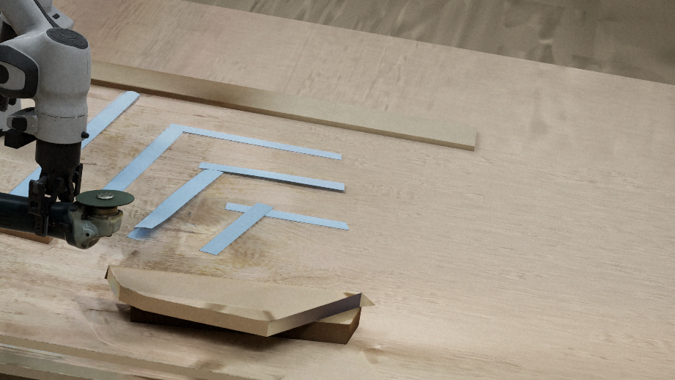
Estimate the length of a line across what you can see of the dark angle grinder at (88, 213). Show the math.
True size ≈ 10.3 cm
Endpoints: (77, 247), (97, 190)
Apparent size = √((97 - 77)² + (247 - 190)²) = 60 px
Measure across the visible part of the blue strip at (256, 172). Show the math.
True size ≈ 29.4 cm
Endpoints: (200, 164), (344, 187)
Apparent size = √((344 - 200)² + (187 - 164)²) = 146 px
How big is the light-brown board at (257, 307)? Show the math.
True size ≈ 42.9 cm
Endpoints: (113, 292), (359, 319)
Apparent size = √((359 - 113)² + (319 - 292)²) = 247 px
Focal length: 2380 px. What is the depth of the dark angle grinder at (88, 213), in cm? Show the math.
Depth = focal length · true size / apparent size = 2380 · 10.3 / 60 = 408.6 cm
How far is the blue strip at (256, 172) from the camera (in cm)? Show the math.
Depth = focal length · true size / apparent size = 2380 · 29.4 / 146 = 479.3 cm
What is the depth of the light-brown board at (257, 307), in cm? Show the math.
Depth = focal length · true size / apparent size = 2380 · 42.9 / 247 = 413.4 cm
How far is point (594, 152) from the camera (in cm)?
524.4
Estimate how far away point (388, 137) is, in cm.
512.7
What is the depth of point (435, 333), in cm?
422.5
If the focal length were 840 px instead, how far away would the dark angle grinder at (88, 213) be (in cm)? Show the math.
Depth = focal length · true size / apparent size = 840 · 10.3 / 60 = 144.2 cm
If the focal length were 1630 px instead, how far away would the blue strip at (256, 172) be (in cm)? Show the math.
Depth = focal length · true size / apparent size = 1630 · 29.4 / 146 = 328.2 cm
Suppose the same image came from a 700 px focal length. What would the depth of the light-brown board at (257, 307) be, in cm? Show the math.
Depth = focal length · true size / apparent size = 700 · 42.9 / 247 = 121.6 cm
